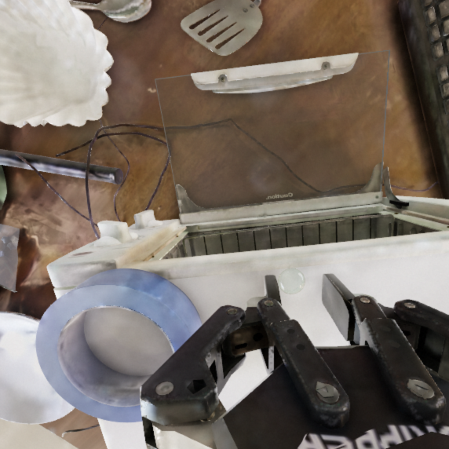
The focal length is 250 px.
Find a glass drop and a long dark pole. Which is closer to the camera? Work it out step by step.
Glass drop: pixel (292, 283), depth ≈ 16.9 cm
Long dark pole: pixel (41, 165), depth ≈ 30.3 cm
Comparison: 16.9 < 30.3
Closer: glass drop
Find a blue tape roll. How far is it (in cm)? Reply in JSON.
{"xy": [65, 334], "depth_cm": 16.5}
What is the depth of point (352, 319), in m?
0.12
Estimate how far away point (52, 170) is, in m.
0.31
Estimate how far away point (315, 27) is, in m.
0.31
